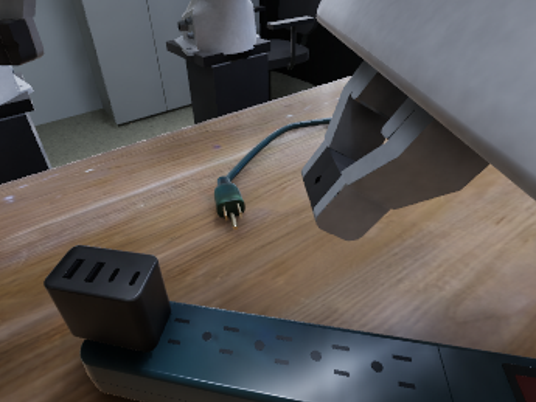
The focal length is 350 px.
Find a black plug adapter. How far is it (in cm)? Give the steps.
Position in the image: (125, 284)
Edge pixels: (43, 282), (170, 307)
Span in pixels = √((170 - 43)² + (307 - 282)²) = 129 px
Real span ≈ 6.6 cm
Distance from the camera = focal length × real span / span in pixels = 350 × 6.6 / 129 = 17.9 cm
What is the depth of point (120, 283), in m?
0.167
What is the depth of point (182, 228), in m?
0.312
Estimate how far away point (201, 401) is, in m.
0.174
